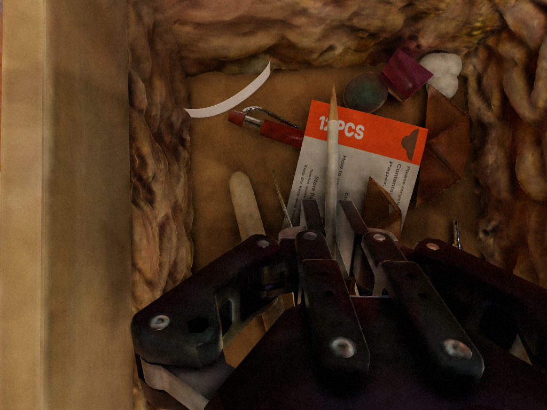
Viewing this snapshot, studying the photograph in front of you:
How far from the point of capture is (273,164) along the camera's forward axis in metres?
0.187

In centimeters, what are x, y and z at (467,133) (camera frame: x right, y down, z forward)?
(10.1, -3.7, 17.1)

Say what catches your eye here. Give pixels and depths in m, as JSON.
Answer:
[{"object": "small purple block", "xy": [403, 72], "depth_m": 0.167}, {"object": "white pencil", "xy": [330, 230], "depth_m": 0.170}, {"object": "folded brown paper", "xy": [445, 164], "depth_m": 0.175}]

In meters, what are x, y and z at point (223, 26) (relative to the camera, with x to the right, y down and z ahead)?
(-0.024, -0.084, 0.155)

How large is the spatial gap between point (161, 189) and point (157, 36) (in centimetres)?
7.2

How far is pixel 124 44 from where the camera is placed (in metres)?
0.122

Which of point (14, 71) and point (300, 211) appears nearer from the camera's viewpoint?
point (14, 71)

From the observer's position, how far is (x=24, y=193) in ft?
0.244

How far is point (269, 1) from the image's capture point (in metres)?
0.139

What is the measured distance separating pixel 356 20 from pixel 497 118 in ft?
0.285

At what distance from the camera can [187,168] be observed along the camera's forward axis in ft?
0.598

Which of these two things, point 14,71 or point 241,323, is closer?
point 14,71

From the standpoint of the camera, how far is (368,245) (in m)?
0.122

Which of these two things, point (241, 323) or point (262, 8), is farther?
point (262, 8)

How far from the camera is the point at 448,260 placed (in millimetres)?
114

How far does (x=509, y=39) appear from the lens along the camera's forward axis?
0.522 ft

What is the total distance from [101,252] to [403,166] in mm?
146

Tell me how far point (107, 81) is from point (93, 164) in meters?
0.030
